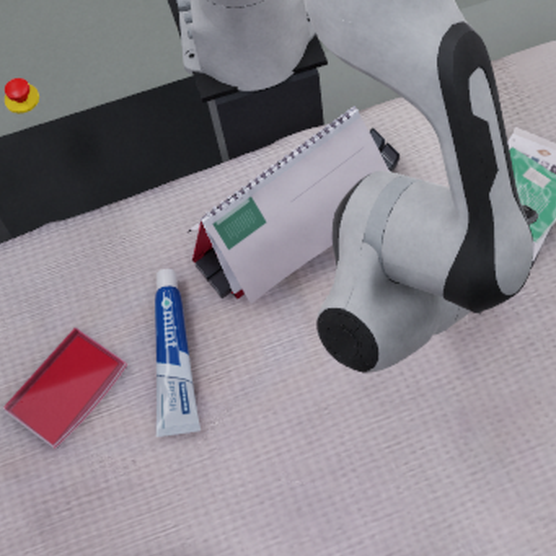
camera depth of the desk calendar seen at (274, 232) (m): 1.20
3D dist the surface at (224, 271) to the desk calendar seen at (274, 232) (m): 0.07
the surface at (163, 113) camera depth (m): 2.10
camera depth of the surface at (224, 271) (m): 1.22
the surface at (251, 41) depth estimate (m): 1.34
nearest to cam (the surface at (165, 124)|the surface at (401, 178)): surface at (401, 178)
